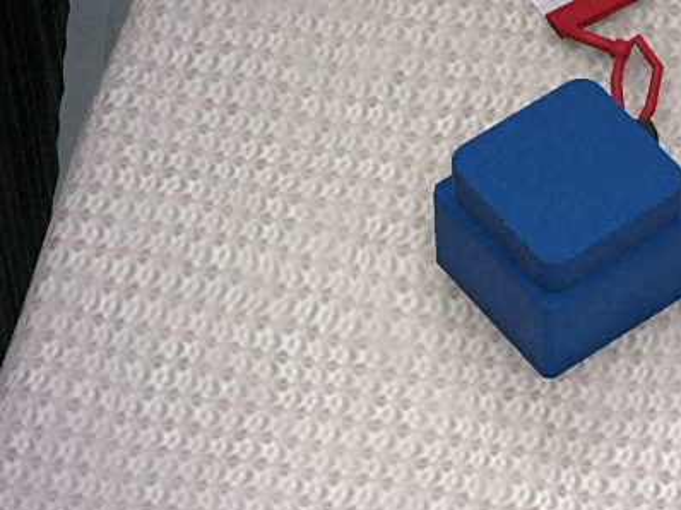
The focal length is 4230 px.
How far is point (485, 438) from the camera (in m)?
1.271
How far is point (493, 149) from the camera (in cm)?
126.7
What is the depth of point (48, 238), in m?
1.320
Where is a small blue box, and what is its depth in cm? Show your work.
Position in the image: (548, 211)
Endpoints: (500, 121), (631, 330)
Apparent size = √((631 − 500)² + (330 − 121)²) = 247 px
Physical size ≈ 7.6 cm
Depth = focal length × physical size ÷ apparent size = 4230 × 7.6 ÷ 247 = 130.2 cm
